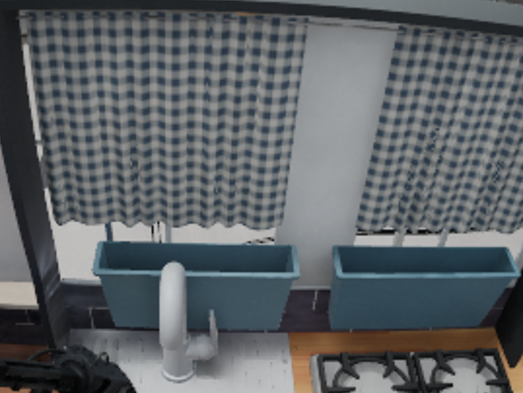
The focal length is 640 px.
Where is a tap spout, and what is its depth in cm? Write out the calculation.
Position in the image: (170, 302)
Edge pixels: (173, 262), (173, 350)
Span in the image = 350 - 262 = 88 px
True span: about 9.7 cm
Depth = focal length * true span / span in the image = 640 * 9.7 / 88 = 70.5 cm
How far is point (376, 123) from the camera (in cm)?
71.1
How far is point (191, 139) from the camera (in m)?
0.69
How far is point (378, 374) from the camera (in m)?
0.87
